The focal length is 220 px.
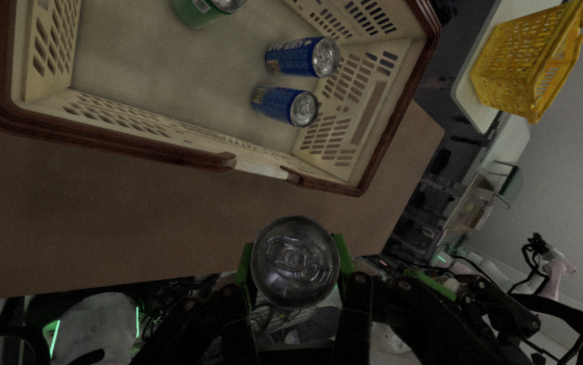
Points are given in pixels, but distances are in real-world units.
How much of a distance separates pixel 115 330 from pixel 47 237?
0.269m

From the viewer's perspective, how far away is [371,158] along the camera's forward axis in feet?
1.143

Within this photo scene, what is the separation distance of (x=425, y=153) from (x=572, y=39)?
1.818 ft

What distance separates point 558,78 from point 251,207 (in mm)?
1244

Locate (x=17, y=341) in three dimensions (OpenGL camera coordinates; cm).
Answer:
(-143.0, -83.2, -110.7)

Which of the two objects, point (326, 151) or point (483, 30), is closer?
point (326, 151)

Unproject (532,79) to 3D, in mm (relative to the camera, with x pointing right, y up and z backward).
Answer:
(710, 302, -673)

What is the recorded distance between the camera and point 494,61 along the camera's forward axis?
0.767 meters

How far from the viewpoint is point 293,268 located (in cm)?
11.9

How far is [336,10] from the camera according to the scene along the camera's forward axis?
338 mm

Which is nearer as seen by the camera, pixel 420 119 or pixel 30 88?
pixel 30 88

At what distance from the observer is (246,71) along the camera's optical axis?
1.247ft

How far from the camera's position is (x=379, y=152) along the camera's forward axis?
337 millimetres

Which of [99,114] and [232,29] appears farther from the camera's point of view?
[232,29]

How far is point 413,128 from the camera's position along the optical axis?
2.508 feet

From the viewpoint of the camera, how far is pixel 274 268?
4.81 inches

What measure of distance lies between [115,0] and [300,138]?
1.104 ft
